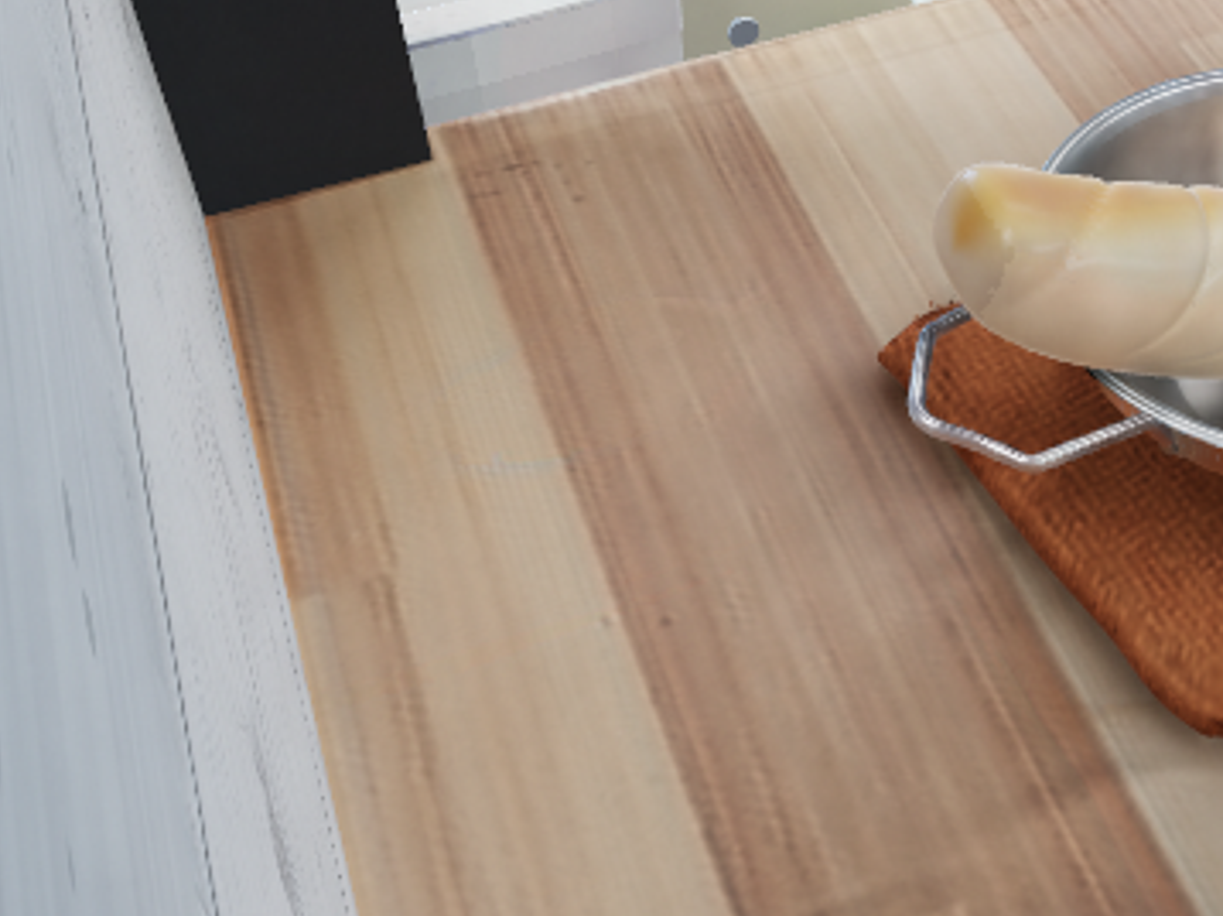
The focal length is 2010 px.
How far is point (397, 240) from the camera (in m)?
0.379
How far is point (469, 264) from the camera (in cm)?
37.4
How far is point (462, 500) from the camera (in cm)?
33.3
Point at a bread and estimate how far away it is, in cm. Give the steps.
Position in the image: (1204, 264)
Opposite edges: (1191, 379), (1212, 188)
Size in the image = sqrt((1212 - 1191)**2 + (379 - 188)**2) = 192 px
Real size ~ 3.0 cm
Distance = focal length * real size / size in the image = 2010 * 3.0 / 192 = 31.4 cm
